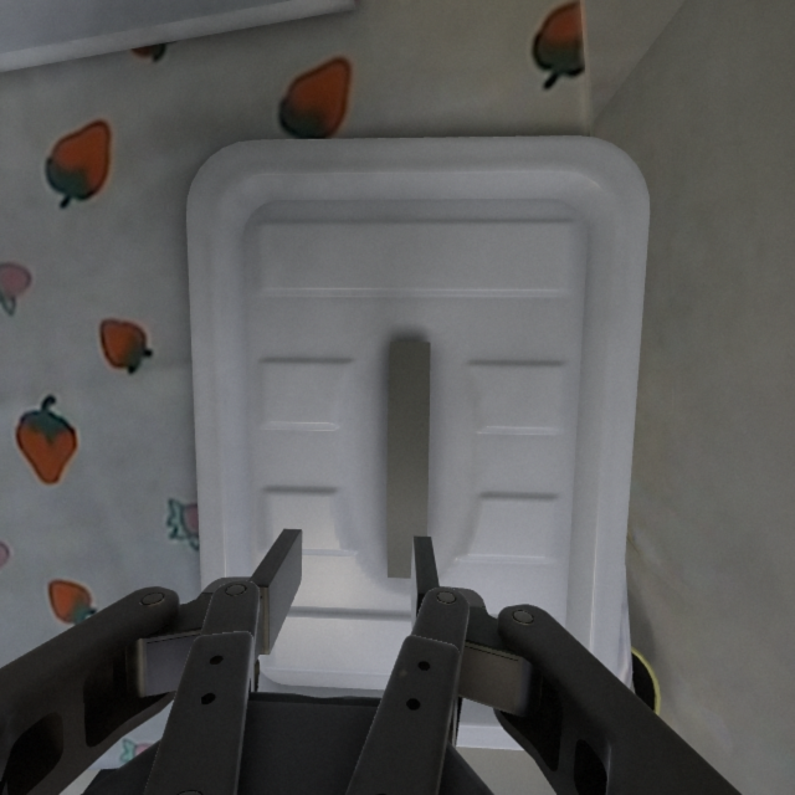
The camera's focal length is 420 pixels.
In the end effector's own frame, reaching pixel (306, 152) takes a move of 3.3 cm to the left, 17.6 cm up and 8.3 cm forward.
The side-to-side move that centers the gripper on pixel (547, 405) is 9.6 cm to the right.
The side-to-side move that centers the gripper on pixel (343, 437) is 1.7 cm to the left.
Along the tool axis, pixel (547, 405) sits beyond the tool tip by 8.2 cm.
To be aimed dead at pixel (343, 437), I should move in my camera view up.
